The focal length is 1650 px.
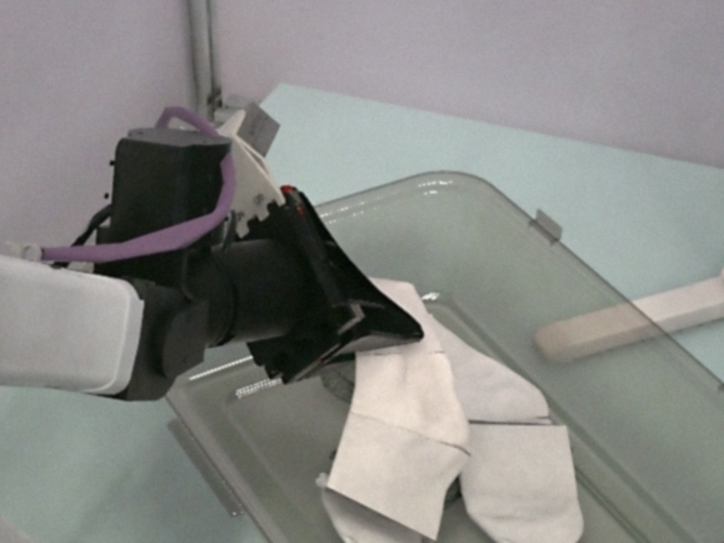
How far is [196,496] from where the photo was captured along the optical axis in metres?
1.09

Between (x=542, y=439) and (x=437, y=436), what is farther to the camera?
(x=542, y=439)

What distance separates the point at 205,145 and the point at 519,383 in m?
0.36

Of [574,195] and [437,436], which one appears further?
[574,195]

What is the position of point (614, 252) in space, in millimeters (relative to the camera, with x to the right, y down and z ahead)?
(202, -15, 1317)

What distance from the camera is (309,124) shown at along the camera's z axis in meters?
1.48

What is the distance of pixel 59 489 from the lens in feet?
3.61

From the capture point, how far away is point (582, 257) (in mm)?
1312

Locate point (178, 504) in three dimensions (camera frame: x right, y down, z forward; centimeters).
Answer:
(-12.0, 15.3, 108.7)

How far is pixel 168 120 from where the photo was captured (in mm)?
973

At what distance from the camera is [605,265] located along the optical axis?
1.30 meters

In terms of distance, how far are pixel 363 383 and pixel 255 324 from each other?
9.6cm

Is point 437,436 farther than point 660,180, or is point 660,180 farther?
point 660,180

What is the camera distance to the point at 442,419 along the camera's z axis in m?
1.02

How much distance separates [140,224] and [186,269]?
0.05 meters

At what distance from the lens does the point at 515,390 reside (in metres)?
1.13

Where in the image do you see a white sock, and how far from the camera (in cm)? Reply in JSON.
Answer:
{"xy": [409, 439], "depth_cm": 100.3}

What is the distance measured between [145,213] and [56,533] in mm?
301
